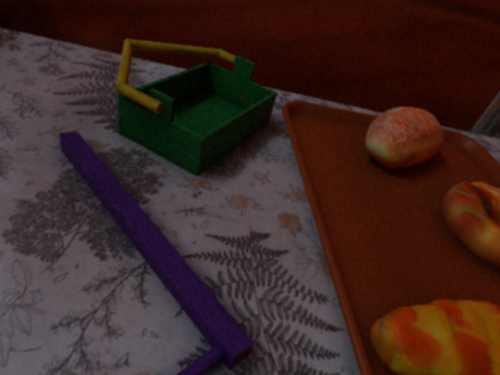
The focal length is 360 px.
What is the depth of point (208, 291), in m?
0.208
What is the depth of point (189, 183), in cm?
29.5
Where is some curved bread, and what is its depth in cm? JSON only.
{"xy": [481, 223], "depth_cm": 30.2}
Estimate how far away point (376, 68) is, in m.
0.534
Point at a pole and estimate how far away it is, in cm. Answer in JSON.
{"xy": [134, 224], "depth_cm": 23.1}
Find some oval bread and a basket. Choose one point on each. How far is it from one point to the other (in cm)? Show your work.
Oval bread: at (391, 142), depth ≈ 35.3 cm
Basket: at (190, 109), depth ≈ 37.0 cm
Gap across the image ≈ 20.1 cm
Depth gap = 37.0 - 35.3 = 1.7 cm
Distance = √(gap across the image² + depth gap²) = √(20.1² + 1.7²) = 20.2 cm
